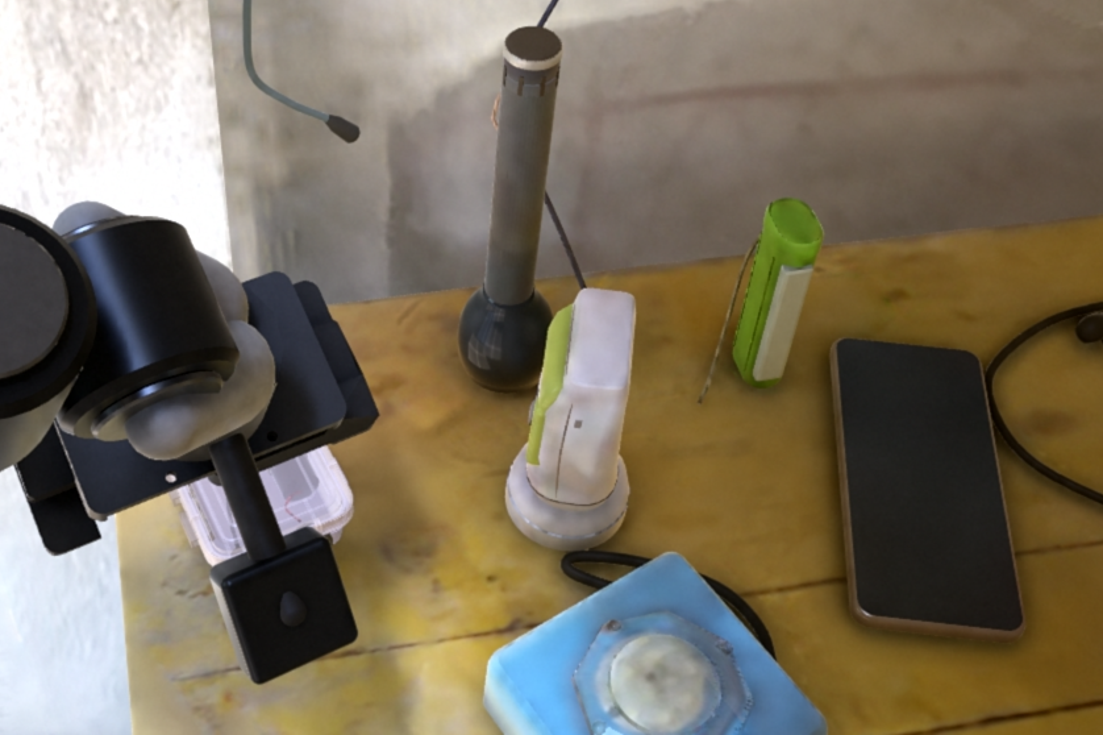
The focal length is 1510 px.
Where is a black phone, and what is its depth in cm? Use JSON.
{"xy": [929, 447], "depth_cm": 73.8}
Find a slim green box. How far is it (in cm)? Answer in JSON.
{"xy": [761, 331], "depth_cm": 74.6}
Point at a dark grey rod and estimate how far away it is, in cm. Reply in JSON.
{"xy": [512, 365], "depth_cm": 74.7}
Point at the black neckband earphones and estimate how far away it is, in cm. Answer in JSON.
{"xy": [1015, 447], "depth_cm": 74.7}
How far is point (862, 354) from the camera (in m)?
0.779
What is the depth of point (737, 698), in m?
0.607
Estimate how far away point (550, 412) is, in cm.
63.0
